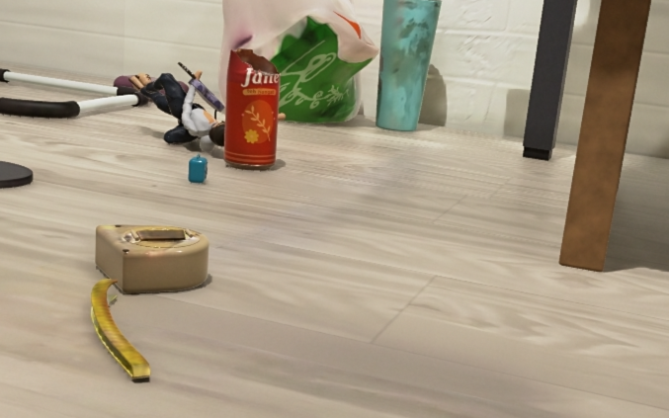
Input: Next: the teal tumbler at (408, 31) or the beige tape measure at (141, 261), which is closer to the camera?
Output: That would be the beige tape measure.
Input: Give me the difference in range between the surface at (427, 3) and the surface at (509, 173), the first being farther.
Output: 0.212 m farther.
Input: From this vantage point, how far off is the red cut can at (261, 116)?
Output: Somewhere near 0.921 m.
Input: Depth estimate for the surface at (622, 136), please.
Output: Roughly 0.641 m from the viewpoint.
